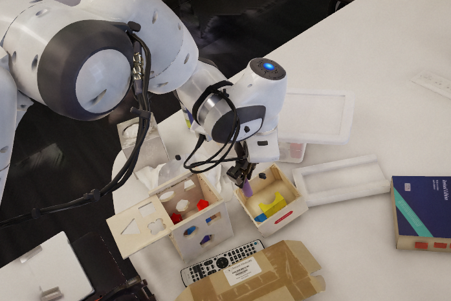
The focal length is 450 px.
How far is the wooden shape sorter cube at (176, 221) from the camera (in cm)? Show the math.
Actual size: about 25.7 cm
Edge pixels: (121, 254), (221, 196)
Size in the image = sqrt((221 - 121)^2 + (254 - 196)^2) = 116 px
Depth = focal length * actual size / size in the image = 450 * 25.7 / 116 = 99.7 cm
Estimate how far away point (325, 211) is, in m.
1.126
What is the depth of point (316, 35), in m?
1.674
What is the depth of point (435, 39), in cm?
152.0
